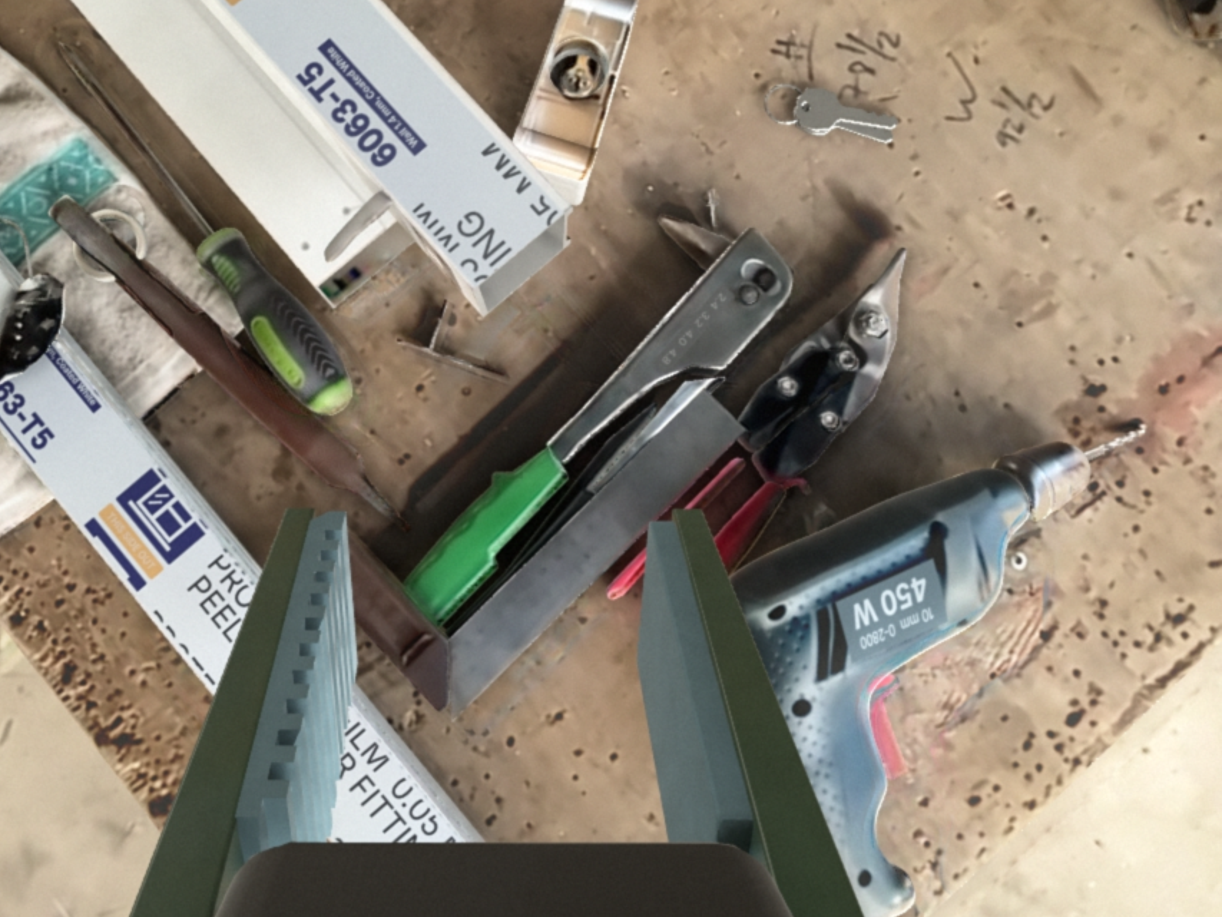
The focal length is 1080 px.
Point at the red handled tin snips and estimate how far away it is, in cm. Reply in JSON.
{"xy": [861, 335], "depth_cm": 54.4}
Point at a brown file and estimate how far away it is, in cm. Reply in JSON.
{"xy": [298, 424], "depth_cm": 55.7}
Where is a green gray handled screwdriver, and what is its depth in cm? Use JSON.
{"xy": [315, 370], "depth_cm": 53.4}
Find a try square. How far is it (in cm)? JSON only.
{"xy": [589, 540], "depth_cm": 53.1}
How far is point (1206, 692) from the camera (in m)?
1.35
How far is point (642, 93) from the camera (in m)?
0.58
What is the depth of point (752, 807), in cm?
9.2
